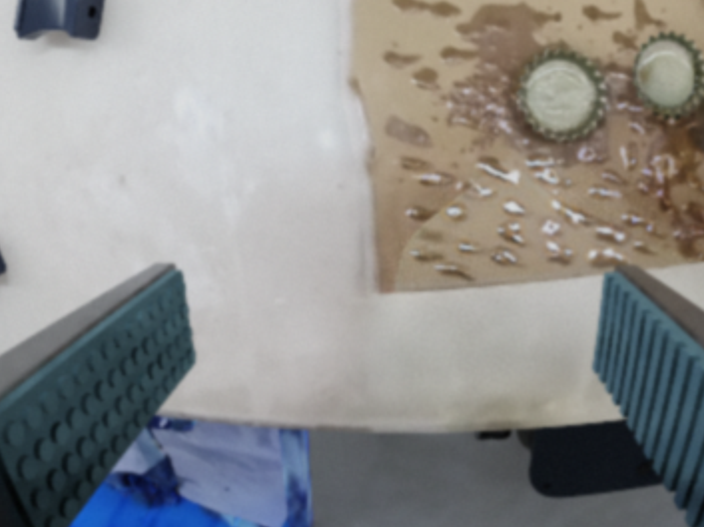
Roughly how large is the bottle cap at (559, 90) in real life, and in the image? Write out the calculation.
Actual size ≈ 3.0 cm
Edges: (532, 63), (596, 127)
Size in pixels = √((596 − 532)² + (127 − 63)²) = 91 px
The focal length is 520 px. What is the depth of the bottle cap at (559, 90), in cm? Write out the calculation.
Depth = focal length × actual size ÷ size in pixels = 520 × 3.0 ÷ 91 = 17.1 cm
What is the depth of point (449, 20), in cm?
16.6
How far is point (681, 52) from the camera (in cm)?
16.3
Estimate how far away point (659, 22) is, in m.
0.166
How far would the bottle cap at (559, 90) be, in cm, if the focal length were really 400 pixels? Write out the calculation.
Depth = focal length × actual size ÷ size in pixels = 400 × 3.0 ÷ 91 = 13.2 cm
